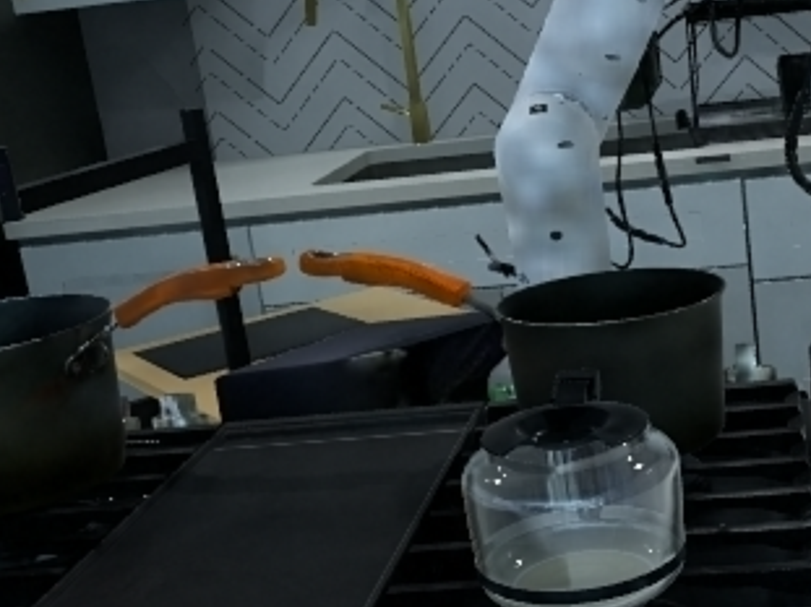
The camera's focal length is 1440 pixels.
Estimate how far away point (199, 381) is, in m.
2.17
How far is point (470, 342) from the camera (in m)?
1.75
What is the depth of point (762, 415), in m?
1.11
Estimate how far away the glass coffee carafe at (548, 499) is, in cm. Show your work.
Real size: about 11.8 cm
Edges: (467, 513), (680, 477)
Size in the image = sqrt((680 - 467)^2 + (513 - 477)^2) = 216 px
Depth = focal length * real size / size in the image = 1440 * 11.8 / 216 = 78.7 cm
